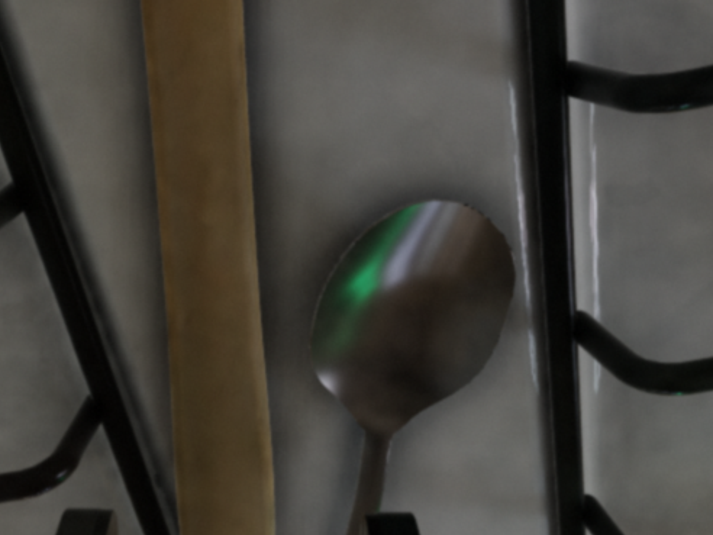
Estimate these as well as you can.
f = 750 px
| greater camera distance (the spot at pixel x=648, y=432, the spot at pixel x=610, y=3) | The spot at pixel x=648, y=432 |
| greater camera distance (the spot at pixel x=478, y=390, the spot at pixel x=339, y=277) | The spot at pixel x=478, y=390 |
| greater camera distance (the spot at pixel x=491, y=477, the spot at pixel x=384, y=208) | The spot at pixel x=491, y=477 |
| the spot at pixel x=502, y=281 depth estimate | 16 centimeters |
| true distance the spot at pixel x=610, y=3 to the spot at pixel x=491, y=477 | 12 centimeters |
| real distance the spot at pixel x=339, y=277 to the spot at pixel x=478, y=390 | 5 centimeters |
